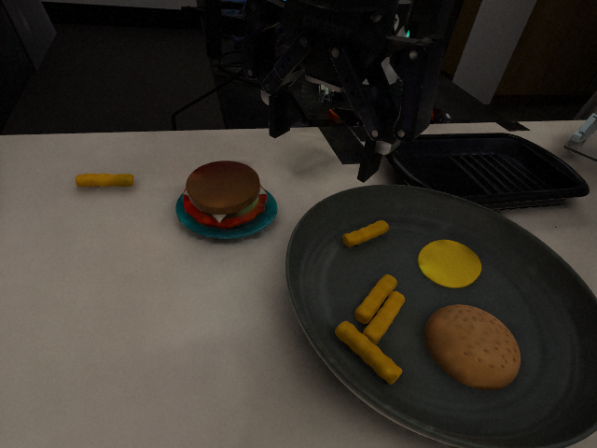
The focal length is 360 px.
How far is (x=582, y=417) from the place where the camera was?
0.223 meters

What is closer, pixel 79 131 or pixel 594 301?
pixel 594 301

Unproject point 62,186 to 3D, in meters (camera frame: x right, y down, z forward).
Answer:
(-0.242, -0.039, 0.374)

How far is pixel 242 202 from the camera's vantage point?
0.326m

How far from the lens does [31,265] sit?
0.294 metres

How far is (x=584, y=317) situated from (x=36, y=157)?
0.552 m

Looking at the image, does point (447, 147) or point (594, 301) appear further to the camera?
point (447, 147)

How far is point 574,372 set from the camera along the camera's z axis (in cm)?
26.3

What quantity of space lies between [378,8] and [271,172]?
0.254 m

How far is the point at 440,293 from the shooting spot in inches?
12.41

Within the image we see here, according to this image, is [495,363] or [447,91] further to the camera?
[447,91]

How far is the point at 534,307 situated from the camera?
1.035 ft

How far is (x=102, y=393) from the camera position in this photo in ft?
0.745

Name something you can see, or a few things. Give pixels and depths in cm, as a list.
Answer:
- toy burger patty [229, 195]: 33.0 cm
- yellow disc [460, 273]: 33.4 cm
- yellow fry [390, 307]: 28.1 cm
- toy burger tomato [262, 200]: 36.3 cm
- toy bun [482, 346]: 25.2 cm

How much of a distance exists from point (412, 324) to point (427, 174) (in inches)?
9.90

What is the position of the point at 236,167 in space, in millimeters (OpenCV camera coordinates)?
(-61, -56, 358)

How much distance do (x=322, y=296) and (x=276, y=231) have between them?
0.303 ft

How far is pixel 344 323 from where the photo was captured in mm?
264
